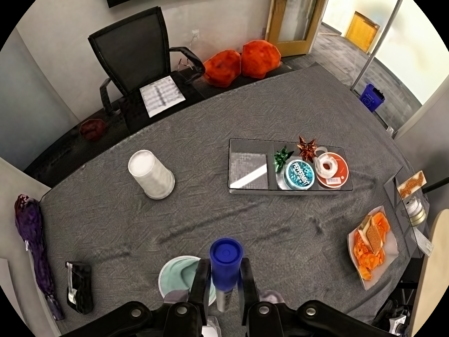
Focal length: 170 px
sideways move needed to align with the white paper cup @ (158, 185)? Answer in a sentence. -> The left/right gap between the gripper fingers and the white paper cup @ (158, 185) measures 5.7 inches to the left.
How far ahead of your fingertips is the white paper cup @ (158, 185), counting only the way the gripper faces? Answer in a sentence. -> For the fingertips to be even with the white paper cup @ (158, 185), the arm must advance 10.5 inches.
